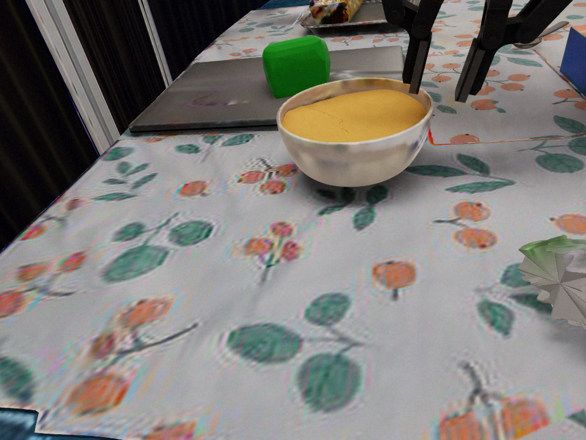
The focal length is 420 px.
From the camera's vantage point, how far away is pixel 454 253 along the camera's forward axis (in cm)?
26.4

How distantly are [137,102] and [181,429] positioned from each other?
0.749m

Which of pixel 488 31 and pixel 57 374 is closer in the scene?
pixel 57 374

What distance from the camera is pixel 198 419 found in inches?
7.93

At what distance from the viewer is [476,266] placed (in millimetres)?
253

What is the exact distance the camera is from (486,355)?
8.14 inches

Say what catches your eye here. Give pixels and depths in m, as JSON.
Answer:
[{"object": "green toy block", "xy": [301, 60], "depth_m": 0.452}, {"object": "grey rectangular slab", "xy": [200, 103], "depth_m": 0.494}, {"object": "bowl", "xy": [377, 152], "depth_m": 0.281}]

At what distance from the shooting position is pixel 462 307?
0.758ft

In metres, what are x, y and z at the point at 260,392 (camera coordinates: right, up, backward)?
(-0.016, -0.085, -0.208)

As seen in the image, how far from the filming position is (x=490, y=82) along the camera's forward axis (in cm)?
45.7

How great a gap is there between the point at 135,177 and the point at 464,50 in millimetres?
442

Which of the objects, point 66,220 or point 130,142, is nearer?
point 66,220

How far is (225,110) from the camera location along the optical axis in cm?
46.6

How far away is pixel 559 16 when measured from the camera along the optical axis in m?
0.601

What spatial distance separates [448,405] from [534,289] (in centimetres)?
9.0

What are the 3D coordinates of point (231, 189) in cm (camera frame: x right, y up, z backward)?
(-5.3, 2.6, -35.9)

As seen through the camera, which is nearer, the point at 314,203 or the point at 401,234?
the point at 401,234

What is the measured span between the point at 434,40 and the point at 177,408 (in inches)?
22.92
